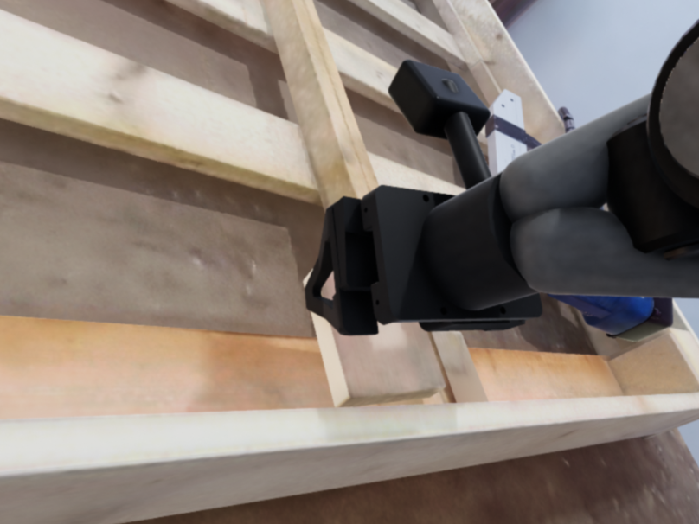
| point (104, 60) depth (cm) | 41.8 |
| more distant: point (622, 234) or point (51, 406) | point (51, 406) |
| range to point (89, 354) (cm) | 29.5 |
